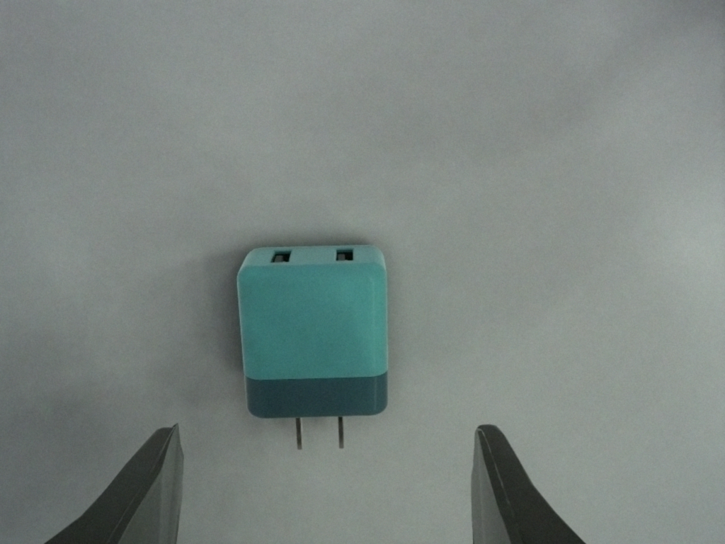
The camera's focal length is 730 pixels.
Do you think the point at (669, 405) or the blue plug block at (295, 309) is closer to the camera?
The blue plug block at (295, 309).
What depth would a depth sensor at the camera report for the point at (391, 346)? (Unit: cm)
Around 22.9 cm.
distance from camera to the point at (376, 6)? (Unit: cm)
Around 20.0 cm.
